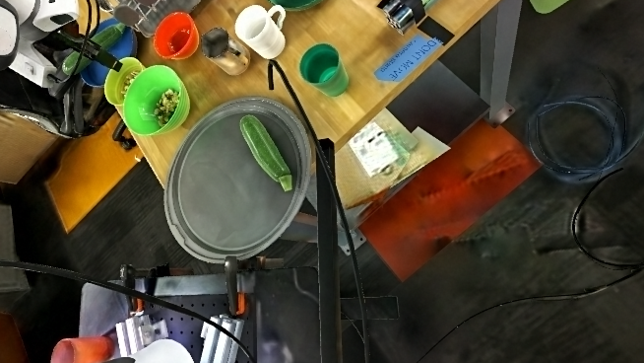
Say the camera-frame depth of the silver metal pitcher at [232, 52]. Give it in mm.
756 millimetres.
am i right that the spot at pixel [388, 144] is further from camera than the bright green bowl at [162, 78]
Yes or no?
Yes.
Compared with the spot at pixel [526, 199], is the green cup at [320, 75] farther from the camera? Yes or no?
No.
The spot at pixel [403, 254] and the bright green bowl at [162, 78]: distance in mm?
960 millimetres.
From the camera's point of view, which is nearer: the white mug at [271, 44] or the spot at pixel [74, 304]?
The white mug at [271, 44].
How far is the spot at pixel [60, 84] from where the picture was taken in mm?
1224 millimetres.
